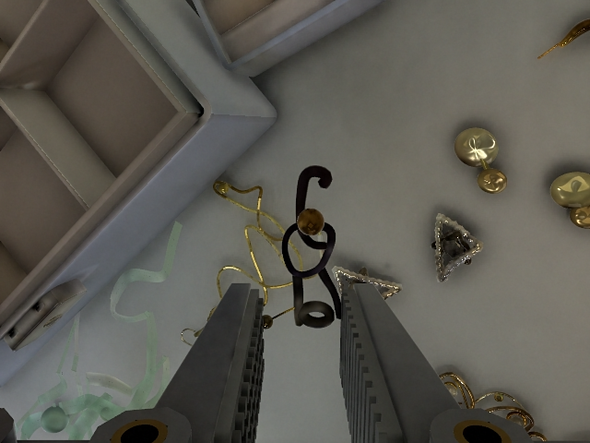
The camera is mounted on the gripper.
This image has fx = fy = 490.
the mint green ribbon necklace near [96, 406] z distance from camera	0.248 m.
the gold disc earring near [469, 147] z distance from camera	0.176 m.
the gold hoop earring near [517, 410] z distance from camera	0.187 m.
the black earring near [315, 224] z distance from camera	0.103 m.
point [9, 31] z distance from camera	0.224 m.
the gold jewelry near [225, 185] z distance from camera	0.207 m.
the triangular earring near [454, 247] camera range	0.179 m.
